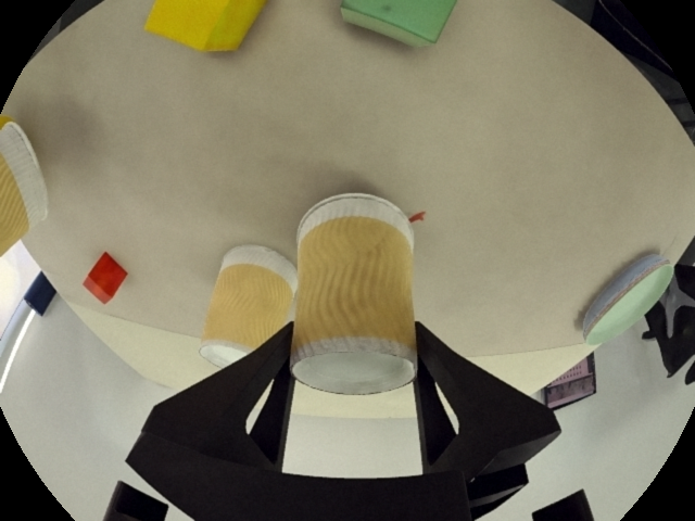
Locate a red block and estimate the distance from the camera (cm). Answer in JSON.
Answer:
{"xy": [111, 270], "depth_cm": 20.4}

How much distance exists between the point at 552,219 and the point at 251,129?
0.230 m

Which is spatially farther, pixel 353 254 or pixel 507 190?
pixel 507 190

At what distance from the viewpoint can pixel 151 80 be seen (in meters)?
0.100

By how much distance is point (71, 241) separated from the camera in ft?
0.628

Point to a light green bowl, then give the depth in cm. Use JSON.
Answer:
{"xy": [603, 332], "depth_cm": 27.8}

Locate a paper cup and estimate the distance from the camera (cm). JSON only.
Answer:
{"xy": [335, 320], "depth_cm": 8.8}

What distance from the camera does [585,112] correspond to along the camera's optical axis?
101 millimetres

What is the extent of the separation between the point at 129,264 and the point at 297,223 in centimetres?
20.8

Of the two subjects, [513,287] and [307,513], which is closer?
[307,513]

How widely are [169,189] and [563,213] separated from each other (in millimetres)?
309

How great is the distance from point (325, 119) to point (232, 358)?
0.552ft

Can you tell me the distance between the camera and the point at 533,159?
13.3cm

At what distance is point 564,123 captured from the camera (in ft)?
0.365

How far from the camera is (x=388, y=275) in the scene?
0.102 meters

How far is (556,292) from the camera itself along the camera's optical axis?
9.04 inches

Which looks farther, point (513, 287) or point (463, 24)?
point (513, 287)

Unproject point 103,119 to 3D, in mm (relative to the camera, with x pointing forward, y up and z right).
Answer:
(110, 103, -179)

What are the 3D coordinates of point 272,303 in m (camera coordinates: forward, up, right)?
(0.174, -0.030, -0.053)

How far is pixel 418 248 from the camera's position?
192 mm
